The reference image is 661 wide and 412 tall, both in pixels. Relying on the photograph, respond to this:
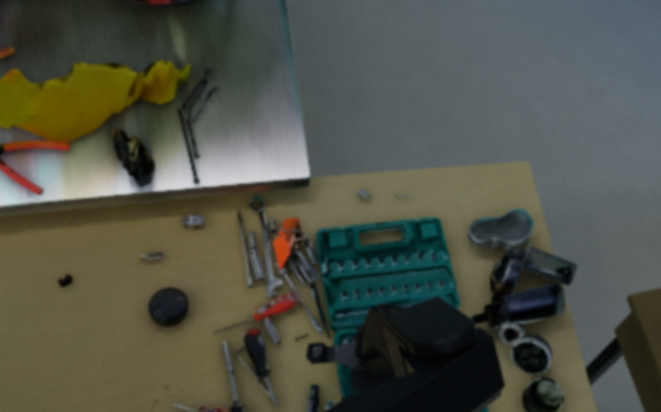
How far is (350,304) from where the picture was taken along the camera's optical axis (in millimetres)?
1542

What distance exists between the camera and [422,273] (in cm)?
159.4

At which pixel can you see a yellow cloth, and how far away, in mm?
(101, 87), 1651 mm

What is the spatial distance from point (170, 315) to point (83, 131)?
365mm

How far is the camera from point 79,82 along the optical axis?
5.394 ft

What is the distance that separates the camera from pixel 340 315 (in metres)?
1.53

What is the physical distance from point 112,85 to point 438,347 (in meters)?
0.92

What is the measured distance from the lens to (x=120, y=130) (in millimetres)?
1615

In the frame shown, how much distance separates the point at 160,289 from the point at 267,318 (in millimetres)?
179

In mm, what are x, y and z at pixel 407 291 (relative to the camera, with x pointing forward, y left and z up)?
(1559, -143, -151)

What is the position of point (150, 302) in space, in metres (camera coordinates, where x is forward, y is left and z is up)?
(1.522, 0.279, -0.153)

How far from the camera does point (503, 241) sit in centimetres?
159.6

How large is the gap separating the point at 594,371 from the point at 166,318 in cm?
108.6

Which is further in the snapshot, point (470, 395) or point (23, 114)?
point (23, 114)

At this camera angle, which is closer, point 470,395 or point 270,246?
point 470,395

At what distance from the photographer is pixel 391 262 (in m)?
1.58

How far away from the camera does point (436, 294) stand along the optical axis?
61.39 inches
